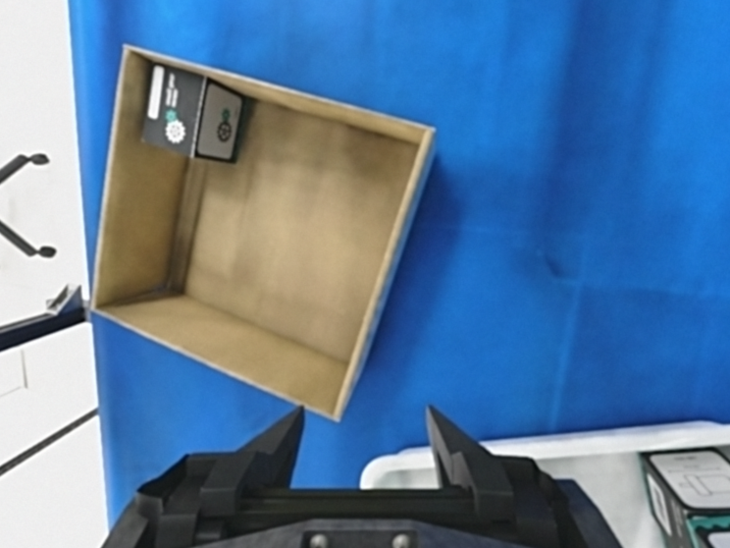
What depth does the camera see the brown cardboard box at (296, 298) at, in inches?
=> 12 inches.
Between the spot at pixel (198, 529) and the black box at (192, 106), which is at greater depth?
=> The black box at (192, 106).
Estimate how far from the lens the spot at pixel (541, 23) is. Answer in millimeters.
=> 215 millimeters.
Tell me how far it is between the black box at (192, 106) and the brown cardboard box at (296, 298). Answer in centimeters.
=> 17 centimeters.
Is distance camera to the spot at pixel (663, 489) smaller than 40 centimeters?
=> Yes.
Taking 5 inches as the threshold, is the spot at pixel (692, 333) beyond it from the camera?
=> Yes.
